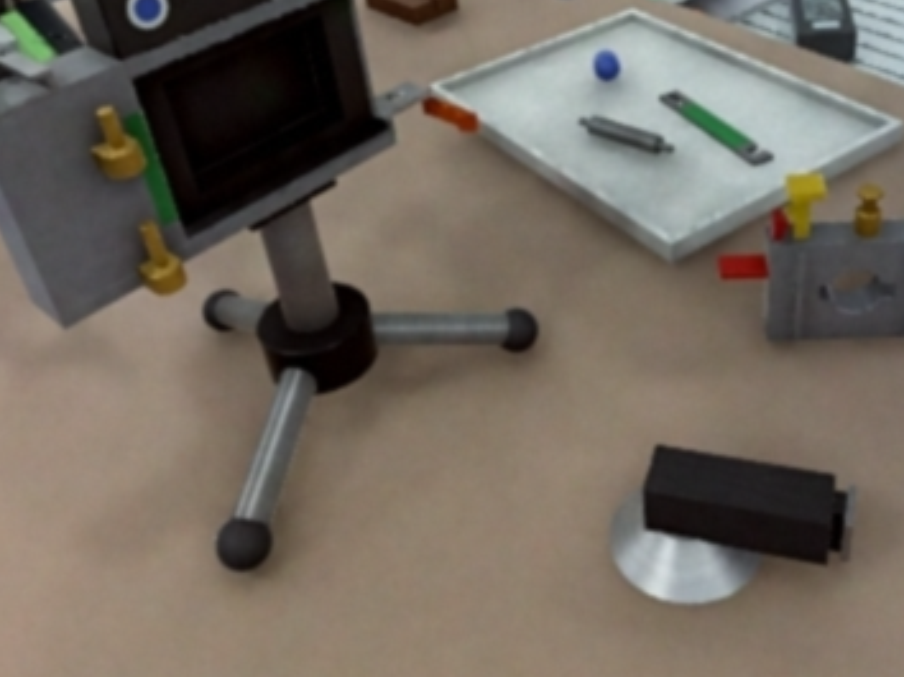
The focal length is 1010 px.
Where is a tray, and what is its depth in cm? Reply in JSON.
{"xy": [831, 136], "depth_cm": 59.9}
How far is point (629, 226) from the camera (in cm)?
53.6
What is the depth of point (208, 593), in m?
0.372
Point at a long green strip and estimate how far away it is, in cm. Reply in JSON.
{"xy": [731, 141], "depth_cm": 59.6}
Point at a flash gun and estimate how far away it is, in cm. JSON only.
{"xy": [667, 535], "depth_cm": 36.0}
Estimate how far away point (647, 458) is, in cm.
40.8
